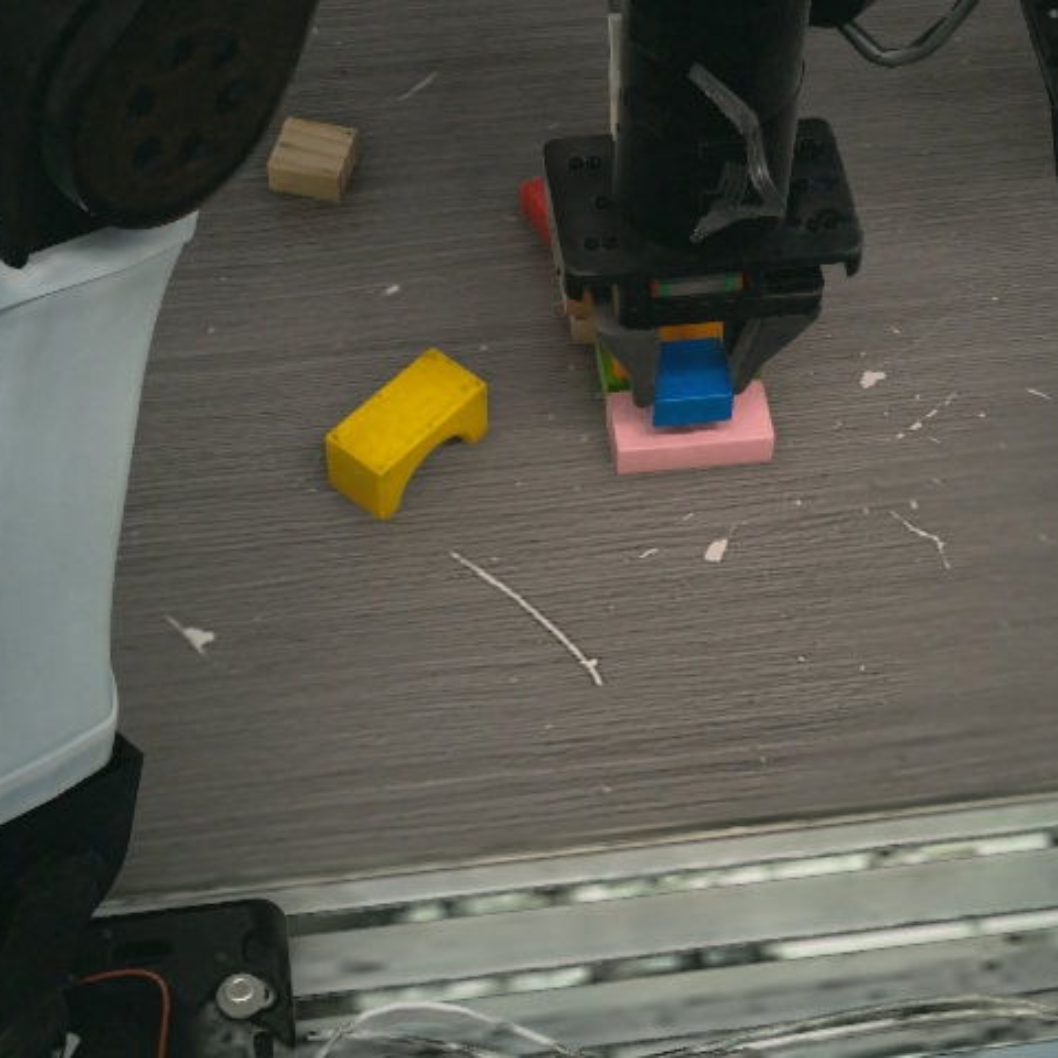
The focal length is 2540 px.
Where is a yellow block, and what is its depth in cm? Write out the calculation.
Pixel: (364, 468)
Opposite edges: (340, 491), (474, 374)
Size in pixels = √((474 - 340)² + (491 - 374)²) = 178 px
Physical size ≈ 6.6 cm
Depth = focal length · physical size / size in pixels = 2540 · 6.6 / 178 = 94.2 cm
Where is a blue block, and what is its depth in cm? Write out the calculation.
Pixel: (699, 378)
Opposite edges: (684, 339), (693, 422)
Size in pixels = √((693 - 684)² + (422 - 339)²) = 83 px
Physical size ≈ 3.2 cm
Depth = focal length · physical size / size in pixels = 2540 · 3.2 / 83 = 97.9 cm
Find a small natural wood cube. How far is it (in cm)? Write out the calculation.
Pixel: (318, 170)
Opposite edges: (273, 151), (352, 166)
Size in pixels = √((352 - 273)² + (166 - 151)²) = 80 px
Physical size ≈ 3.2 cm
Depth = focal length · physical size / size in pixels = 2540 · 3.2 / 80 = 101.6 cm
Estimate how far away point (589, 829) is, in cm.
86.8
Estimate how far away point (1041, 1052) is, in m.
0.82
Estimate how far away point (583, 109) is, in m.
1.08
